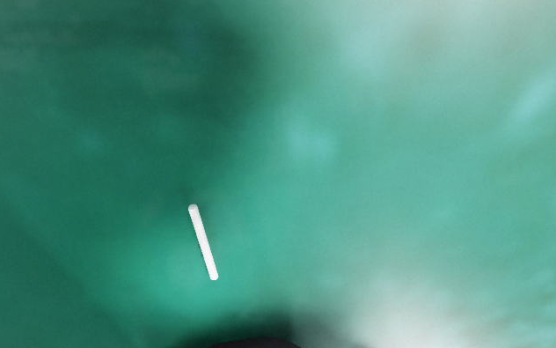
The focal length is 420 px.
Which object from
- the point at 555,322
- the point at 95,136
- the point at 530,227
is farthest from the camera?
the point at 555,322

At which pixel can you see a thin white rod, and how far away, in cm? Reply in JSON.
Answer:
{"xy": [195, 222], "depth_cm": 7.2}

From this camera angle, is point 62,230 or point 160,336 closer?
point 62,230

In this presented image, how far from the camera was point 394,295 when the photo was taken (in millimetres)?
94

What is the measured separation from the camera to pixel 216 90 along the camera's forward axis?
0.202 ft

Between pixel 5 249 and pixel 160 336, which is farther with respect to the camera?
pixel 160 336

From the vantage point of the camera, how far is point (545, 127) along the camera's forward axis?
73 millimetres

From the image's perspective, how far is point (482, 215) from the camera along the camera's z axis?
8.3 centimetres

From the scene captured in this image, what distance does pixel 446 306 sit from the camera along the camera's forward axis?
0.099 m

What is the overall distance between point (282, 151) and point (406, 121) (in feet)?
0.063

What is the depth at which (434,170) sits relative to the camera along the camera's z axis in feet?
0.247

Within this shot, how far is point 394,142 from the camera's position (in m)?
0.071

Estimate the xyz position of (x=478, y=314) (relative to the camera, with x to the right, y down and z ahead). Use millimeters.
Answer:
(46, 33, 102)

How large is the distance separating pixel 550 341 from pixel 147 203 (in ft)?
0.352

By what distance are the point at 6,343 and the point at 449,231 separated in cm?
10.2

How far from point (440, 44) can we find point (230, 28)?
2.9 cm

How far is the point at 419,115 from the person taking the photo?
0.069 m

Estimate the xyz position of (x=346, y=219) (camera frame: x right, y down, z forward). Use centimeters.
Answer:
(1.2, 0.9, 7.9)
